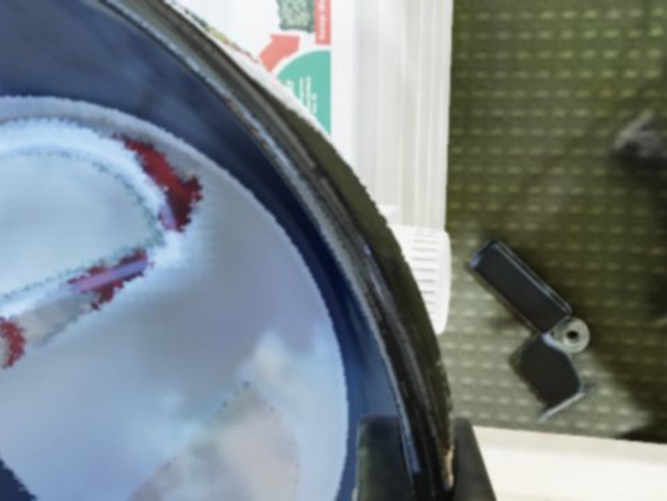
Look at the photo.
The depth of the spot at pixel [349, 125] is 336 millimeters.
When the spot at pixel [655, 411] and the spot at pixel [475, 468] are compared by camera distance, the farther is the spot at pixel [655, 411].
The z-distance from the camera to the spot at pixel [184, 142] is 142 millimeters.
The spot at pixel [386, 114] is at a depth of 422 millimeters.
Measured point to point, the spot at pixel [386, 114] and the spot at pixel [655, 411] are 685 millimeters apart.
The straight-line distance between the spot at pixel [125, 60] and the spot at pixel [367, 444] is 84 millimeters.
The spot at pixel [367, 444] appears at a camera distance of 99 millimeters.
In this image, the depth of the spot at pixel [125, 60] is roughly 129 millimeters.
